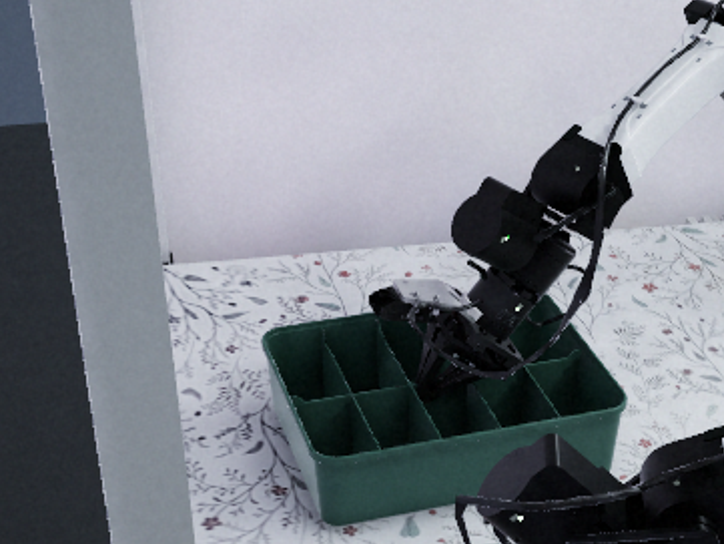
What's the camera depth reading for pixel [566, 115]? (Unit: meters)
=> Roughly 1.93m.
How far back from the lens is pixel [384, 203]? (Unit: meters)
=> Roughly 1.95m.
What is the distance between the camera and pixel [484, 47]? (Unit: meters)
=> Roughly 1.87m.
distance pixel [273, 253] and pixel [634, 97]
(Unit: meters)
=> Roughly 0.61m.
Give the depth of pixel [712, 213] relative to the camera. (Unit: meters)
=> Roughly 2.03m.
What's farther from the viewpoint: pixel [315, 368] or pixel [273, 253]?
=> Pixel [273, 253].
